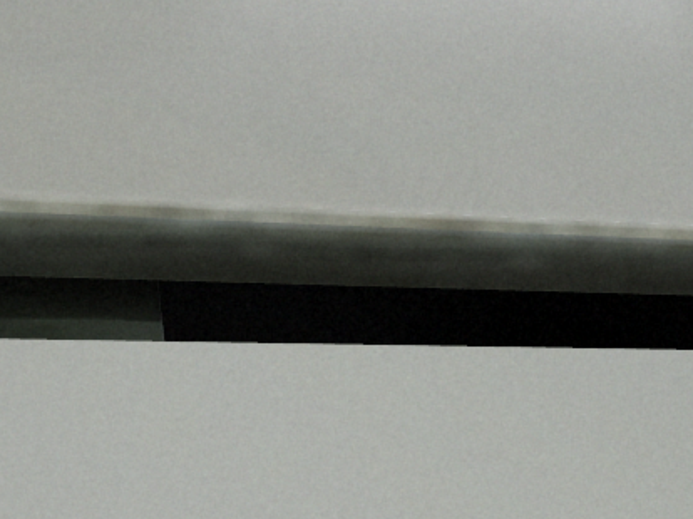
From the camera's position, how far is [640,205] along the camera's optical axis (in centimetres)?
17.6

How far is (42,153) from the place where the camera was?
162 mm

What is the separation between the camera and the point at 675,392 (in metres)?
0.15

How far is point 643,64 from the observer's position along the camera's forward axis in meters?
0.20

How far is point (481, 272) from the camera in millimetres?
173

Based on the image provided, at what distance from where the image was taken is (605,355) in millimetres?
156

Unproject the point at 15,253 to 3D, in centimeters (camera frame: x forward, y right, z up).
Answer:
(16.1, -3.3, 0.1)

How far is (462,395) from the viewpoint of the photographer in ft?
0.48

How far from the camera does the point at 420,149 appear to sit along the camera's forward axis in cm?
17.6

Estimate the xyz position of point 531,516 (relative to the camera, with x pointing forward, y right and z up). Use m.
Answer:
(0.138, 0.016, -0.022)

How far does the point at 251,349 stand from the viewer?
0.15 meters

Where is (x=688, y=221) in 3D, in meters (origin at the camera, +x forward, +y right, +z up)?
(0.175, 0.038, 0.004)
